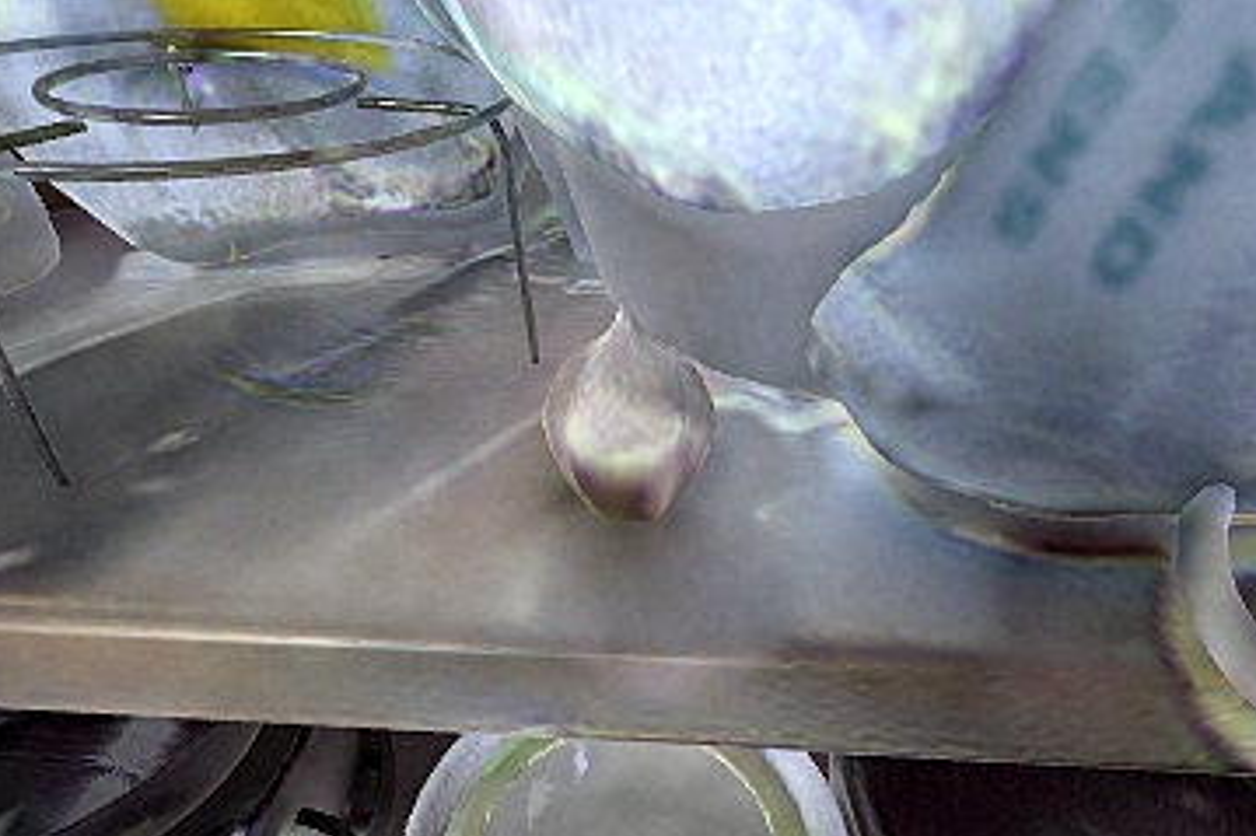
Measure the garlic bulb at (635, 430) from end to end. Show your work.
Physical size ≈ 4.1 cm
Edges: (567, 362), (690, 486)
Size in pixels = √((690 − 567)² + (486 − 362)²) = 175 px
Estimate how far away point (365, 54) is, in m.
0.271
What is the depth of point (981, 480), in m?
0.148
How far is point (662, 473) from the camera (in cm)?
15.5
